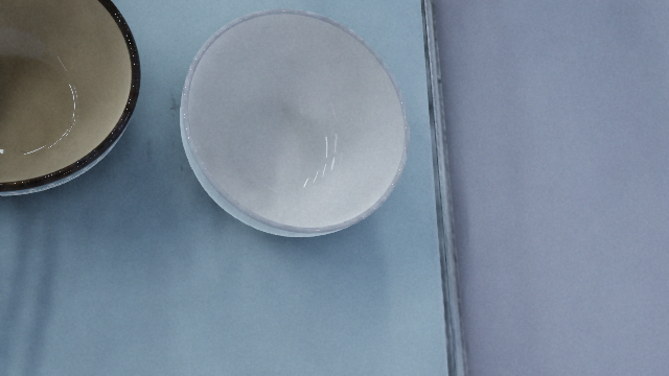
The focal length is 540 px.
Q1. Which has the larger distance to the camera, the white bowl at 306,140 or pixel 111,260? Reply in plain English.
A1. Of the white bowl at 306,140 and pixel 111,260, the one farther from the camera is the white bowl at 306,140.

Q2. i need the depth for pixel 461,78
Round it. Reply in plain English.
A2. Measured from the camera, pixel 461,78 is 17 inches away.

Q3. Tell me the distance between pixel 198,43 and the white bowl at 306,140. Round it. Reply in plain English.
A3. A straight line from pixel 198,43 to the white bowl at 306,140 would be 3 inches long.

